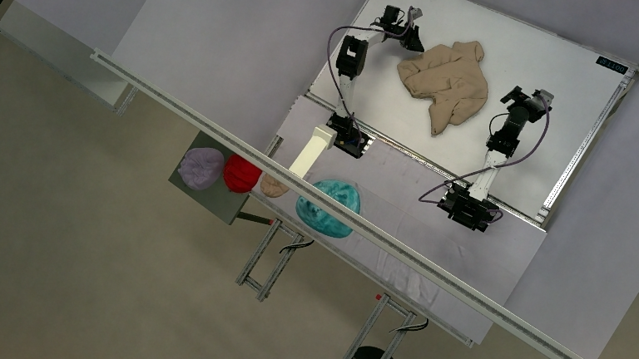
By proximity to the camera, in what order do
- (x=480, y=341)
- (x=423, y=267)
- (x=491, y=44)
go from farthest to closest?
1. (x=491, y=44)
2. (x=480, y=341)
3. (x=423, y=267)

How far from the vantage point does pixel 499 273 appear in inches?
62.87

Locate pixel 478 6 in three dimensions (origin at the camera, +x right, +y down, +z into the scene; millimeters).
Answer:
(705, -768, 1829)

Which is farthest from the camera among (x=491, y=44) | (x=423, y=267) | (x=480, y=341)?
(x=491, y=44)

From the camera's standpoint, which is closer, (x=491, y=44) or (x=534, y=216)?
(x=534, y=216)

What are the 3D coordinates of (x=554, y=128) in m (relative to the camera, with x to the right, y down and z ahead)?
(0.938, -0.204, 1.650)

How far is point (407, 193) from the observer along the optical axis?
5.734ft

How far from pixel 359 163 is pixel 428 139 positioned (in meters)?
0.316

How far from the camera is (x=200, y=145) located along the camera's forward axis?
206.9 centimetres

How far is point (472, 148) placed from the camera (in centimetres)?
171.8

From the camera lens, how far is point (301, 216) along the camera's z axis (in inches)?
71.13

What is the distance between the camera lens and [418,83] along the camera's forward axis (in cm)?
179.4

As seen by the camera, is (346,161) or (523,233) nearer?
(523,233)

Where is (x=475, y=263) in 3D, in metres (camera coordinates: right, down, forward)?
(0.614, 0.332, 1.626)

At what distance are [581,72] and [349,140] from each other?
3.180ft

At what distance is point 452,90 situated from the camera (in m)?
1.730

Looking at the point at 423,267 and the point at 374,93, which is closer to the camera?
the point at 423,267

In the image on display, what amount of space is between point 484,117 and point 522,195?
0.356 metres

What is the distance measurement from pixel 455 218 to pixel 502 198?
45.0 centimetres

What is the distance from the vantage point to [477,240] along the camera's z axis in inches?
64.60

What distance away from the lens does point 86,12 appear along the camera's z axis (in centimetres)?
184.0

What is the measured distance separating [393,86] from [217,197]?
97.2 centimetres

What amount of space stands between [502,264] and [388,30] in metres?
1.026
